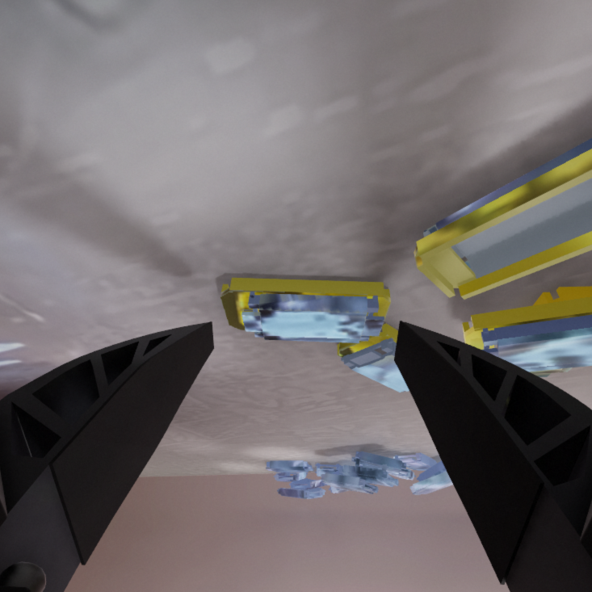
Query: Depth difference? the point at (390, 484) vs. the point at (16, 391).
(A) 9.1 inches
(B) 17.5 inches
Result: A
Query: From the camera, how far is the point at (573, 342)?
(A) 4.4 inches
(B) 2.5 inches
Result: A
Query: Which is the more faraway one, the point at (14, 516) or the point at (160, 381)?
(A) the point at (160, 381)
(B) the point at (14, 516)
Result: A
